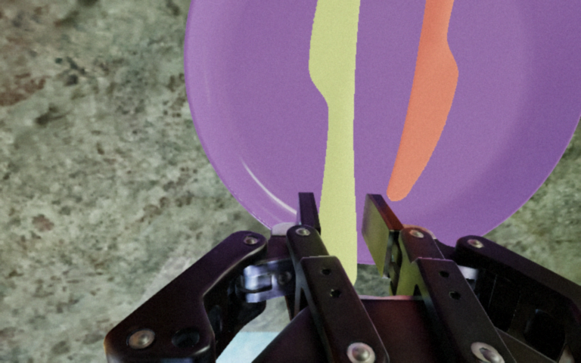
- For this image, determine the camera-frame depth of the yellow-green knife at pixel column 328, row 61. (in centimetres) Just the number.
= 16.8
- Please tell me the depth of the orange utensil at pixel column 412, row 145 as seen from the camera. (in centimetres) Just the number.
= 18.2
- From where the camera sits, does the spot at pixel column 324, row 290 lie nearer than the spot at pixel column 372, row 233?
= yes
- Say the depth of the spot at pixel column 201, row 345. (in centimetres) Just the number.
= 7.7
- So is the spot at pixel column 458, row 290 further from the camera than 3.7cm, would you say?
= yes
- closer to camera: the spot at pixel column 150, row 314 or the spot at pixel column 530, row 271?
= spot at pixel column 150, row 314
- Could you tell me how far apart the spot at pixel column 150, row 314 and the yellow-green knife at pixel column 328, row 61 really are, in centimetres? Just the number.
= 13.1
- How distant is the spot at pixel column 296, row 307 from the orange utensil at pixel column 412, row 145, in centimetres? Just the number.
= 11.0
